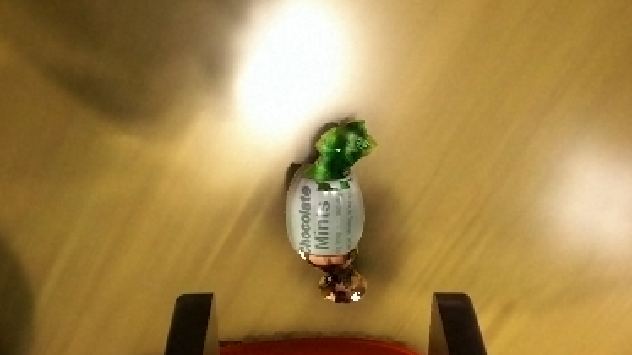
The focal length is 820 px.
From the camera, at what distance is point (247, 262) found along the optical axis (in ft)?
0.791

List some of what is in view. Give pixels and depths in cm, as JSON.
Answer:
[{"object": "wrapped mint", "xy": [326, 240], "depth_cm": 22.0}]

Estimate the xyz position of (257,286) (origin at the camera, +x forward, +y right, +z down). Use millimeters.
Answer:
(245, -17, 32)

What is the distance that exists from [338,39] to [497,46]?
0.041 meters

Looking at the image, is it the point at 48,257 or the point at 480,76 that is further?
the point at 48,257

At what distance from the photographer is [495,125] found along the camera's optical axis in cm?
22.3

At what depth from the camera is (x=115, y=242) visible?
0.777ft

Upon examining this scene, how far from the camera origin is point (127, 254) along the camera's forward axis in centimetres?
23.9

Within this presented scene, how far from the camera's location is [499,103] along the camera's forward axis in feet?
0.722

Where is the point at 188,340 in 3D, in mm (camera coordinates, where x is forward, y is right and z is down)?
(143, -22, 28)

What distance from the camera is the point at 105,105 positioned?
0.712ft

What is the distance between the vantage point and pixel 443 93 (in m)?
0.218

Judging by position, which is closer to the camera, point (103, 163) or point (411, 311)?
point (103, 163)

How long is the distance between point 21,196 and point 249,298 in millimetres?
72

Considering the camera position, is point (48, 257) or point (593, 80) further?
point (48, 257)

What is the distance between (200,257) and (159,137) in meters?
0.040

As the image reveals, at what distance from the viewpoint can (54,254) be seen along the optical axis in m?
0.238
